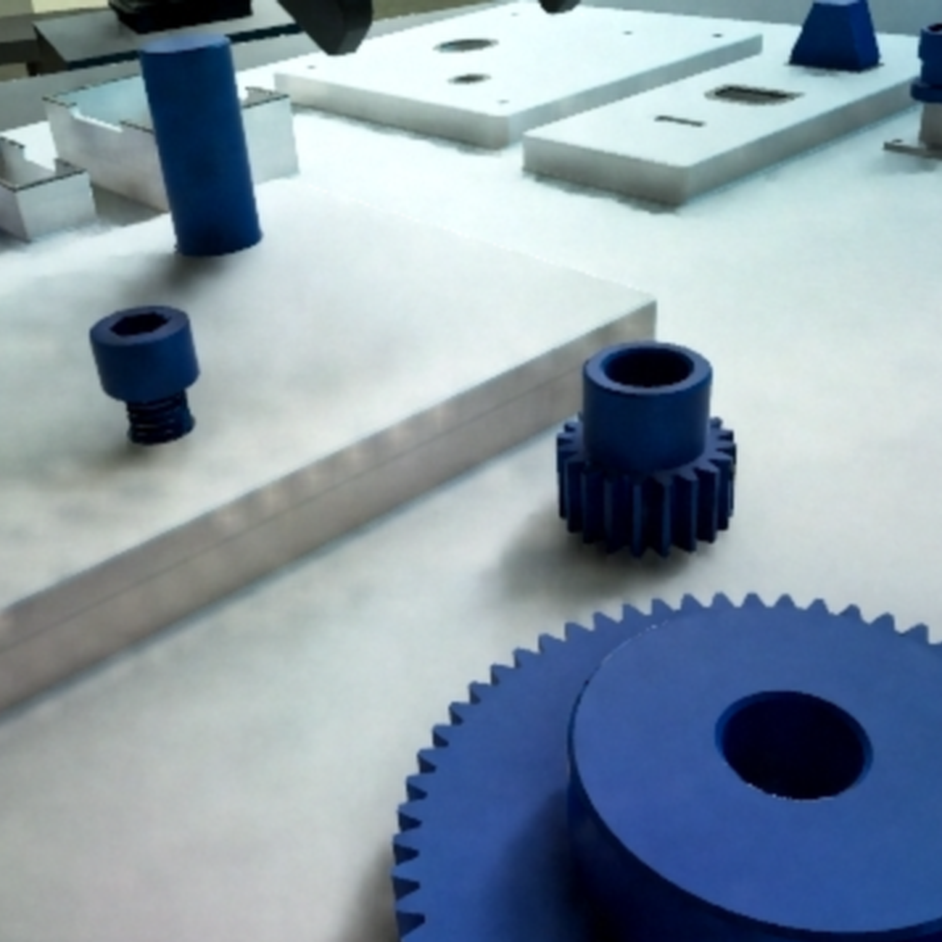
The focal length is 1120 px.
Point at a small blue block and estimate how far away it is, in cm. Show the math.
Position in the image: (853, 40)
Endpoints: (800, 35), (875, 35)
Apparent span = 875 - 800 = 75 px
True span: about 1.9 cm
Distance from the camera = focal length * true span / apparent span = 1120 * 1.9 / 75 = 28.4 cm
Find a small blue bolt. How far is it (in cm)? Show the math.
Position in the image: (146, 354)
Endpoints: (135, 309), (162, 443)
Apparent span = sqrt((162 - 135)^2 + (443 - 309)^2) = 137 px
True span: about 1.8 cm
Distance from the camera = focal length * true span / apparent span = 1120 * 1.8 / 137 = 14.7 cm
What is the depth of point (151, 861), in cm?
10.5
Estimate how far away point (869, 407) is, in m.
0.163
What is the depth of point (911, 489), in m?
0.145
